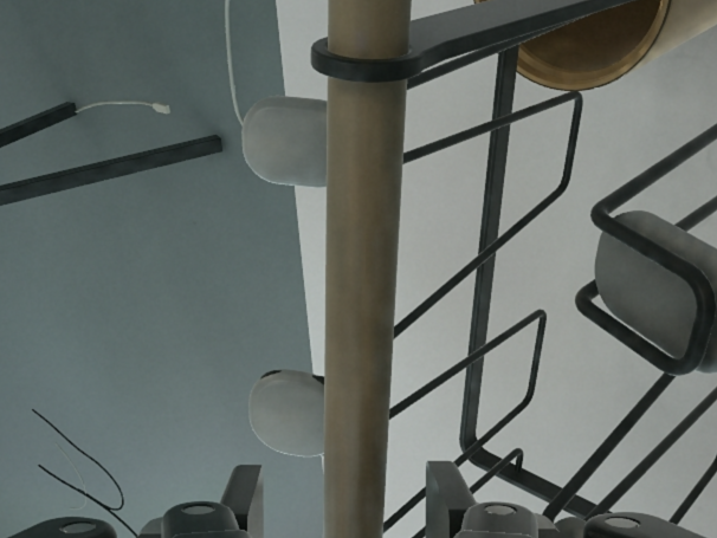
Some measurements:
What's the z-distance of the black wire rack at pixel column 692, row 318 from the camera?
153 mm.
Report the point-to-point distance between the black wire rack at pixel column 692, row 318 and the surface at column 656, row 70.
348 mm.
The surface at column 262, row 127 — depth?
222 mm.
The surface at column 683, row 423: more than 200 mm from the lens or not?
Yes.
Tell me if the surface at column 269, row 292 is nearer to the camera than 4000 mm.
Yes.
